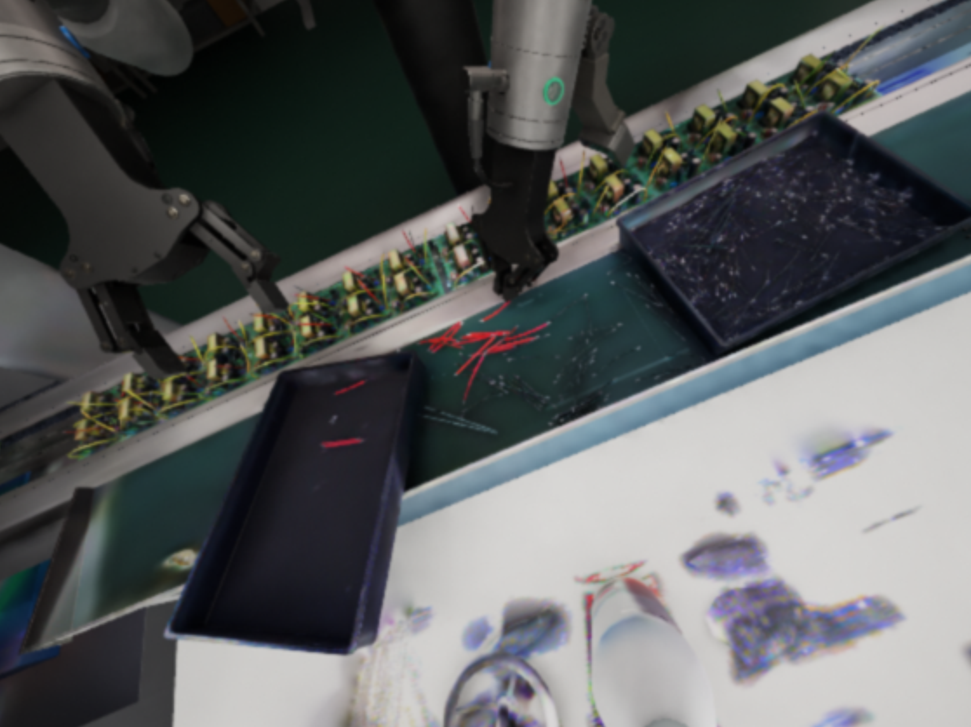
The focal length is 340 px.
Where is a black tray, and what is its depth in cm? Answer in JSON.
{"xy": [284, 550], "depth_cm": 29.3}
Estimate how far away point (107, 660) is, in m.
0.64
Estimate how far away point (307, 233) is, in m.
1.74
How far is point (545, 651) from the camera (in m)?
0.33
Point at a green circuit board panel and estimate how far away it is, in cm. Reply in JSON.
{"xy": [397, 286], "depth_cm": 41.3}
